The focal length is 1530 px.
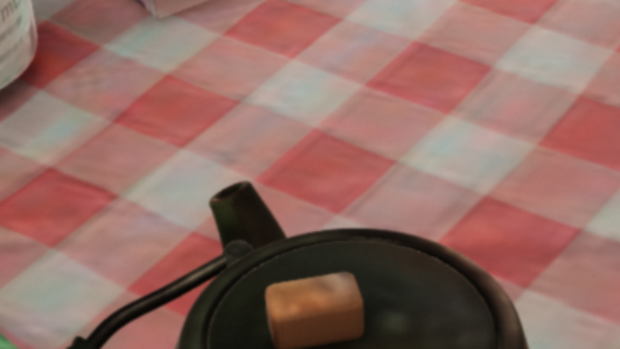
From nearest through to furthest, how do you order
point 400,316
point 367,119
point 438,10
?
point 400,316, point 367,119, point 438,10

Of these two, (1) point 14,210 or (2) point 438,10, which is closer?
(1) point 14,210

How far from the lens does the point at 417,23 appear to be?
52.5 cm

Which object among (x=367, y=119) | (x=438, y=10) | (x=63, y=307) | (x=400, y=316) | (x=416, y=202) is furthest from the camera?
(x=438, y=10)

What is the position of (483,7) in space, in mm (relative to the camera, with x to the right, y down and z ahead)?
(60, -58, 531)

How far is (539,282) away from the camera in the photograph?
415 mm

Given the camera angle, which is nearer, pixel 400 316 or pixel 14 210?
pixel 400 316

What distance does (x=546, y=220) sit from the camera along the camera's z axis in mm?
436

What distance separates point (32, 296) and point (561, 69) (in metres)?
0.189

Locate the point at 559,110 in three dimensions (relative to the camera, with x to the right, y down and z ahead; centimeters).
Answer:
(7.8, -2.0, 47.9)

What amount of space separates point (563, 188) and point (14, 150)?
16.9 centimetres

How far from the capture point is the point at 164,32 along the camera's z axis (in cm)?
52.9

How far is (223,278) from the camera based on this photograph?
32.6cm

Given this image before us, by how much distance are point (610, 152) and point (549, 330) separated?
0.082 meters

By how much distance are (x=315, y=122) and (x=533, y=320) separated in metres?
0.110

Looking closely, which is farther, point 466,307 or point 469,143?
point 469,143

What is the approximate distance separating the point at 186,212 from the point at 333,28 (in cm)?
10.9

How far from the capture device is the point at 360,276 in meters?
0.320

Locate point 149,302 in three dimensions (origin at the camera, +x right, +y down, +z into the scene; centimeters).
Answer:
(-3.5, 2.8, 33.0)

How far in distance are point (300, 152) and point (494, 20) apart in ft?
0.322

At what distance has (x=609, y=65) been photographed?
0.498 meters

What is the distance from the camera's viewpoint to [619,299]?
408 millimetres

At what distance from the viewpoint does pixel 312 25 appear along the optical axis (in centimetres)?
52.7
